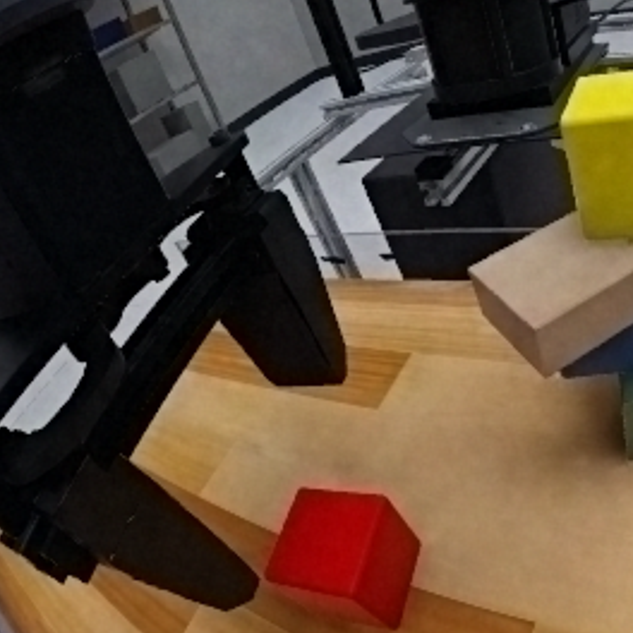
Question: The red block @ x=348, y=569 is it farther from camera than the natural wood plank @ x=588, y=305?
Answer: Yes.

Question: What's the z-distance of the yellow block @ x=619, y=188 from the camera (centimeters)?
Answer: About 9.0 cm.

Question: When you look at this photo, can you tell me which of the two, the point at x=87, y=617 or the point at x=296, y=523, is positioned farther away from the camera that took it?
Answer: The point at x=87, y=617.

